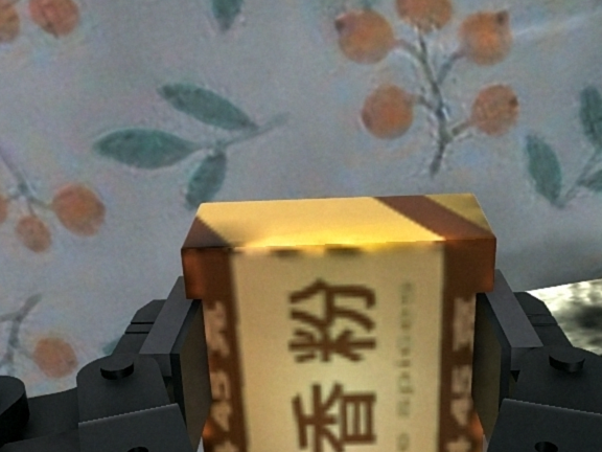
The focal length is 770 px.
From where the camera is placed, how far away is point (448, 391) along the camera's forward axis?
14.8 centimetres

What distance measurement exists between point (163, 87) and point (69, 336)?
12.4 centimetres

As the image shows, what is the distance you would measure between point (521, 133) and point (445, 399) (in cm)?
18.5

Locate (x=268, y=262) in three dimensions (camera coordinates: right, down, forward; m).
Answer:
(-0.006, 0.007, 0.139)

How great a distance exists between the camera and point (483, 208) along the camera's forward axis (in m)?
0.321

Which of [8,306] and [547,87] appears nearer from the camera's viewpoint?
[547,87]

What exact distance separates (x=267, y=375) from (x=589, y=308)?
7.91 inches

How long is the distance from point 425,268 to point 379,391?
2.8 centimetres

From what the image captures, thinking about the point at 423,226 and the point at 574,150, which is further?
the point at 574,150

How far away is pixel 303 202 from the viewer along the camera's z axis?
157 millimetres

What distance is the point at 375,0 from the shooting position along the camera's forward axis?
292 millimetres

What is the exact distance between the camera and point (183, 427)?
9.1 centimetres

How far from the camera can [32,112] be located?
31.3cm

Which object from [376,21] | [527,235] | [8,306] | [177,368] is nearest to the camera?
[177,368]

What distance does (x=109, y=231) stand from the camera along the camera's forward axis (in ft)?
1.086

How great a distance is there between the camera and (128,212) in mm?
328

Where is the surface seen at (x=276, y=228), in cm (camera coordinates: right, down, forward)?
(-0.5, 0.0, 14.5)

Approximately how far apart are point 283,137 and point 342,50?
1.64 inches

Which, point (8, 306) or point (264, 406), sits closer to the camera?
point (264, 406)

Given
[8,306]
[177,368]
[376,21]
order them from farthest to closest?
[8,306] > [376,21] > [177,368]

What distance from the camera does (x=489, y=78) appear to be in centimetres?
30.1

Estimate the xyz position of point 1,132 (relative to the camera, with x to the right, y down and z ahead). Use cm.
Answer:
(-12.2, -3.8, 31.7)

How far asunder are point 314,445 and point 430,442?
23mm
